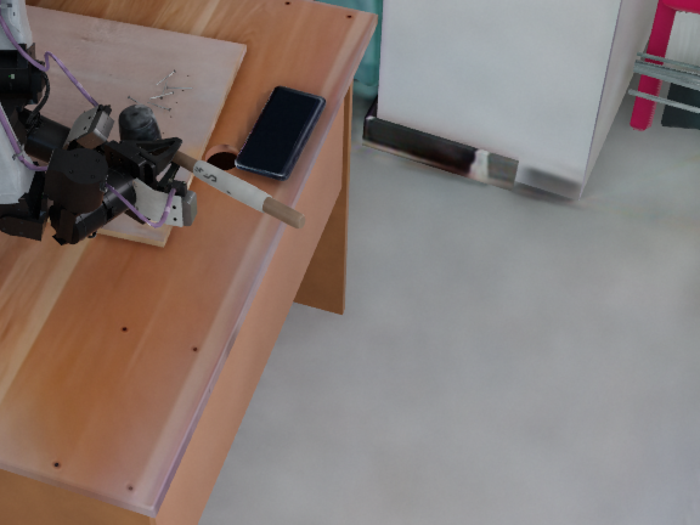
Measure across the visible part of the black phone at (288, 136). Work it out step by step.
Real size ~ 8.3 cm
Endpoints: (256, 120), (306, 145)
Size in pixels = sqrt((306 - 256)**2 + (145 - 120)**2) = 56 px
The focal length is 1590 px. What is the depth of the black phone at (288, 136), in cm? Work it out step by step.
Distance = focal length * real size / size in pixels = 1590 * 8.3 / 56 = 235.7 cm
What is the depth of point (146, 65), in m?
2.339
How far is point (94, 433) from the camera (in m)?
1.959
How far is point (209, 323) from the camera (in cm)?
205.7
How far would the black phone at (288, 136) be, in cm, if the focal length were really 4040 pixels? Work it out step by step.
Distance = focal length * real size / size in pixels = 4040 * 8.3 / 56 = 598.8 cm
